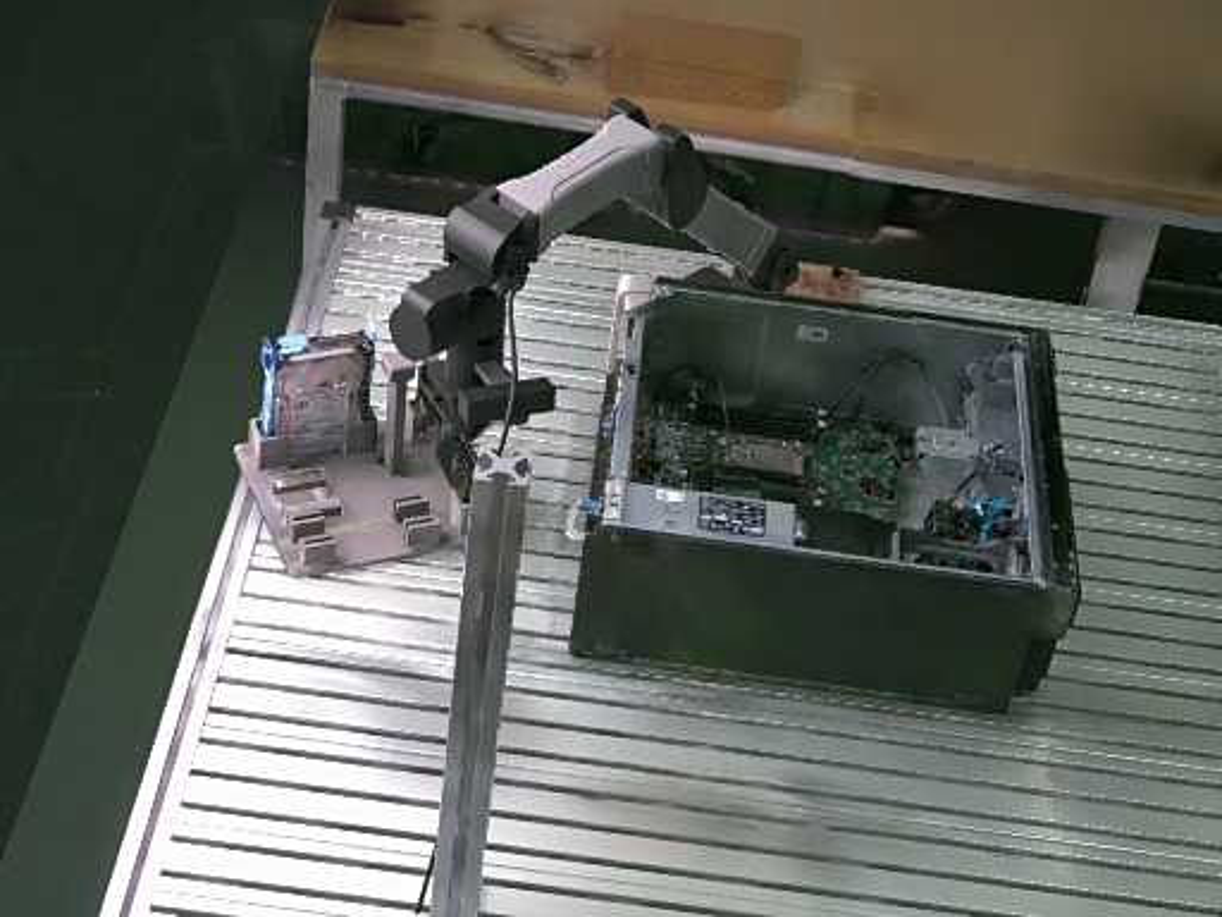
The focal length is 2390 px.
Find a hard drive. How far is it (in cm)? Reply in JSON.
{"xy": [294, 397], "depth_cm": 244.0}
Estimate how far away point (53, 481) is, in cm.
369.7
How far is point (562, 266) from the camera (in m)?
2.844
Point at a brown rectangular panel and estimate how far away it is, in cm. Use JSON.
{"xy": [710, 65], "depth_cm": 339.3}
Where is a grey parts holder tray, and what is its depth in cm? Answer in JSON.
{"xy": [313, 519], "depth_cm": 239.9}
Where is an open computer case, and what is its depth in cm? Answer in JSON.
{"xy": [679, 557], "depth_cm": 224.0}
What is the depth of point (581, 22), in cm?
345.1
